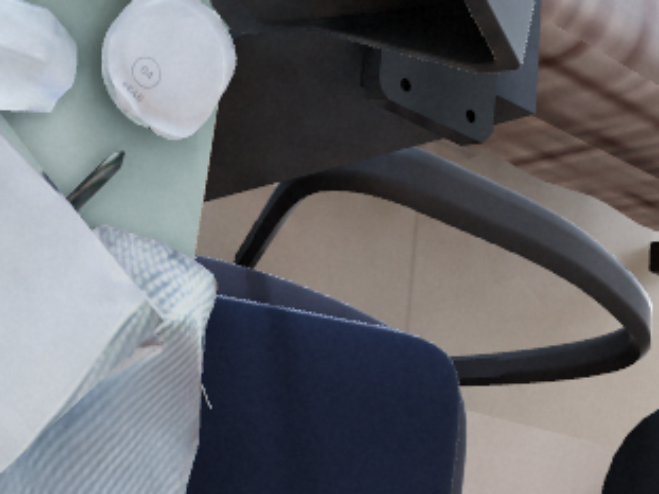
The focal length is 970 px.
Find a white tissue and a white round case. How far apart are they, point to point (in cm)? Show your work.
White tissue: at (32, 51), depth ≈ 36.9 cm
White round case: at (145, 58), depth ≈ 38.1 cm
Offset in the image plane ≈ 4.2 cm
Depth offset = 38.1 − 36.9 = 1.2 cm
Total distance = √(offset in the image plane² + depth offset²) = √(4.2² + 1.2²) = 4.4 cm
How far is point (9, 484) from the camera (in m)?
0.341
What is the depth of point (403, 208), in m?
1.531
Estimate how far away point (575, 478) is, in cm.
165.7
